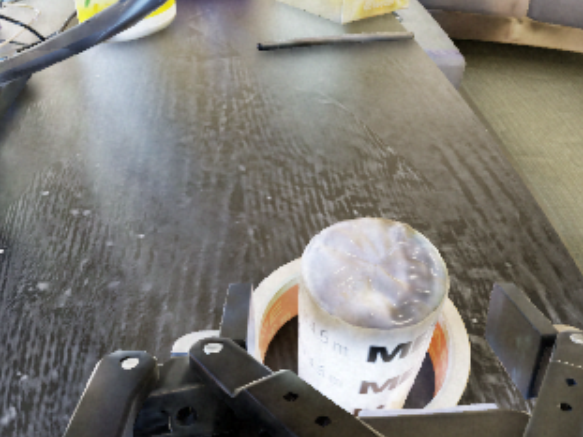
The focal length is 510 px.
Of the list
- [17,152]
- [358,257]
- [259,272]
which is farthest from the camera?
[17,152]

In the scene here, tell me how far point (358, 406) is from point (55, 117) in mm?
342

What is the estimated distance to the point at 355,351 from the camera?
15.3cm

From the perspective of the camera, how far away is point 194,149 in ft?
1.13

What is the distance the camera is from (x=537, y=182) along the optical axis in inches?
59.01

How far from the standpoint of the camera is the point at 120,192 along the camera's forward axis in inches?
12.28

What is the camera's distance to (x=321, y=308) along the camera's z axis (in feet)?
0.49

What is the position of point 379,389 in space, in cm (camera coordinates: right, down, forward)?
(3.1, 6.0, 16.9)

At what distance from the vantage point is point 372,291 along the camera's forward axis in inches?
6.06

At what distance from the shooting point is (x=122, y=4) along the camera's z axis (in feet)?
0.27

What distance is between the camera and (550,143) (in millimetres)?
1675

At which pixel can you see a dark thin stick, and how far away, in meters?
[347, 40], 0.471 meters

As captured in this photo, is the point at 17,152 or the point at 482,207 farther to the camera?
the point at 17,152

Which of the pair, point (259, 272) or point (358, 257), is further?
point (259, 272)

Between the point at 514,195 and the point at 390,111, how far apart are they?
0.12 metres

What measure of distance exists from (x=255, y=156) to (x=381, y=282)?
19.8 cm

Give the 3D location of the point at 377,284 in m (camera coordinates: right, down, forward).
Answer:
(0.027, 0.020, 0.155)

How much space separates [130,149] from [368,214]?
174 millimetres
